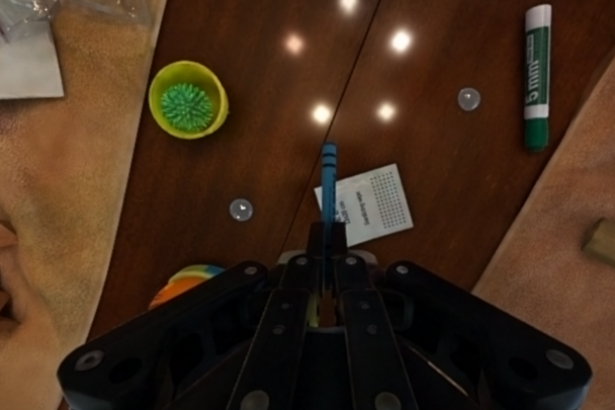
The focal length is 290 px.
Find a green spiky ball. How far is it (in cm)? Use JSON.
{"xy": [188, 100], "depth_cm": 23.1}
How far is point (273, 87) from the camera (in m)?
0.263
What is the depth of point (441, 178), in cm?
27.5
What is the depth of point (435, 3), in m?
0.255
